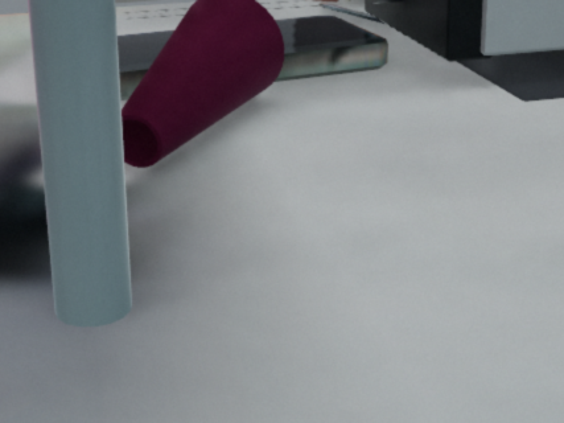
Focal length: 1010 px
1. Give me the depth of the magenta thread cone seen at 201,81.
15.5 inches.
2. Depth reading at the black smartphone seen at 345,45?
19.6 inches.
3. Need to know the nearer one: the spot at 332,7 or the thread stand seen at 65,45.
The thread stand seen at 65,45.
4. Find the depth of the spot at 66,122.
9.5 inches.
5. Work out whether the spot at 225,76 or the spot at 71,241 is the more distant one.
The spot at 225,76.
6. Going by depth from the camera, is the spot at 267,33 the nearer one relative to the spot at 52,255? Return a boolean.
False
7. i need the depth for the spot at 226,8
16.9 inches.
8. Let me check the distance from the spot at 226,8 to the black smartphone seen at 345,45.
3.4 inches.
